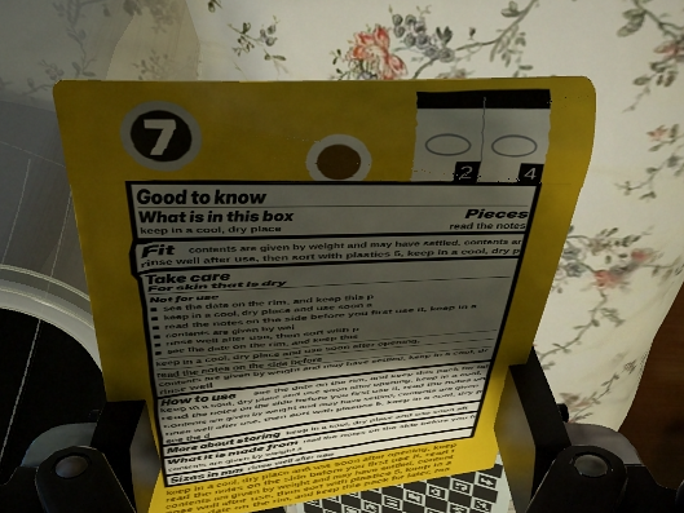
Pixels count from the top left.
Is distance camera to the spot at pixel <210, 233> smaller than 6 cm?
no

Can you estimate how far the yellow package at <322, 286> is from the spot at pixel <635, 220>? I need it in centimeters. Use a full sentence.
A string stretched from the spot at pixel <635, 220> to the yellow package at <322, 286> would measure 42.3 cm.

Compute the depth of the yellow package at <322, 286> in camera coordinates. I need it in centimeters. Use a full sentence.
The range from the camera to the yellow package at <322, 286> is 14.0 cm.

Is the spot at pixel <219, 253> more than 30 cm from where the picture was taken?
no

am i right that the spot at pixel <20, 447> is further from camera than the spot at pixel <230, 22>
no

Which is nearer to the camera, would you say: the spot at pixel <450, 259> or the spot at pixel <635, 220>? Use a full sentence.
Looking at the spot at pixel <450, 259> and the spot at pixel <635, 220>, the camera sits closer to the spot at pixel <450, 259>.

the depth at the spot at pixel <270, 76>? I need it in centimeters. Use a full sentence.
The spot at pixel <270, 76> has a depth from the camera of 46.6 cm.

Q: distance between the spot at pixel <230, 22> and the spot at pixel <20, 447>? I need it in centimeters. Reply in plain English.
Straight-line distance, the spot at pixel <230, 22> to the spot at pixel <20, 447>: 24.0 cm.

